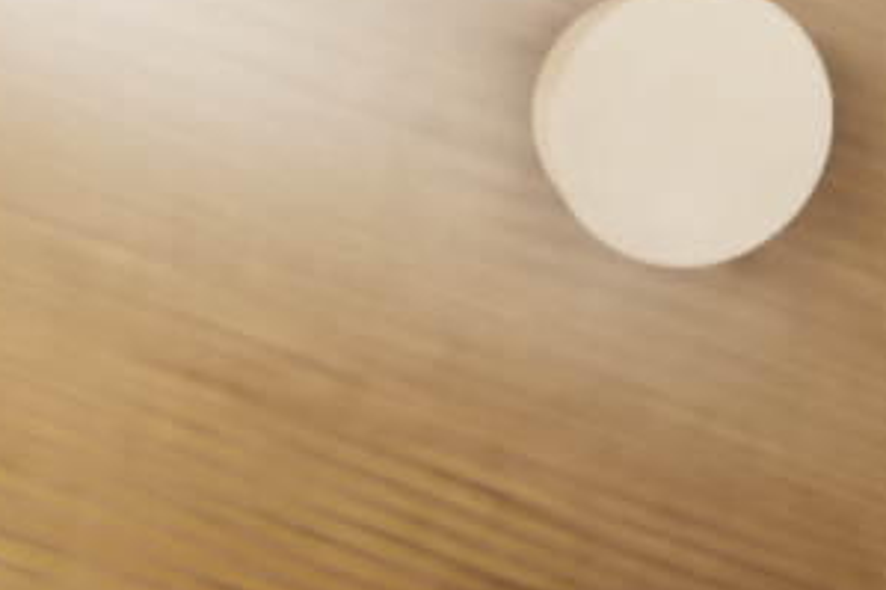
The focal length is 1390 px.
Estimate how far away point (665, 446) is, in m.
0.182
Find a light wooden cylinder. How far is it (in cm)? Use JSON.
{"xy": [641, 93], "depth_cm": 14.1}
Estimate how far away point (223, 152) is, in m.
0.173
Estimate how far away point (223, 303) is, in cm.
17.8
